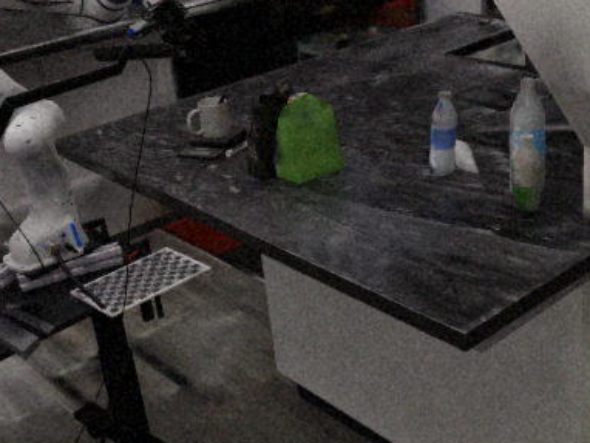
I'm wondering how far the black scale near (212, 152) is from the green bag near (314, 118). (in m) Tell me briefly.
Answer: Around 0.38 metres, point to point.
Depth reading at the black scale near (212, 152) in m? Tell me briefly.
Answer: 2.62 metres.
Tell me the distance from the viewpoint to the green bag near (314, 118). (in m) Tell me briefly.
Answer: Close to 2.36 metres.
Determine the distance from the water bottle near (444, 144) to pixel (213, 135). (in m) Tell me briefly.
Answer: It comes to 0.70 metres.
Camera-to-water bottle near (444, 144) range in m? Tell me briefly.
Answer: Approximately 2.28 metres.
How far is pixel (40, 184) from me, looking through this camera in m? Tell me briefly.
Answer: Pixel (40, 184) sits about 2.45 metres away.
